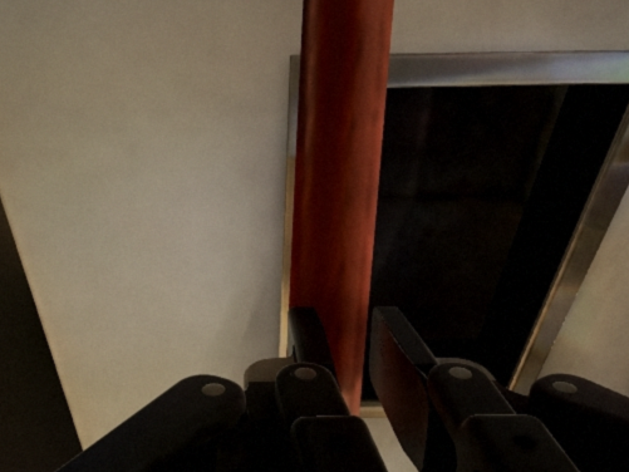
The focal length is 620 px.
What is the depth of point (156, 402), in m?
0.110
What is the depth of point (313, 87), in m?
0.147
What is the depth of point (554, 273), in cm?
37.9
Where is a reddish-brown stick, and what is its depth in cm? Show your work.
Position in the image: (362, 26)
Endpoints: (295, 171), (379, 178)
Apparent size = sqrt((379 - 295)**2 + (178 - 171)**2) = 84 px
Physical size ~ 2.1 cm
Distance = focal length * physical size / apparent size = 620 * 2.1 / 84 = 15.5 cm
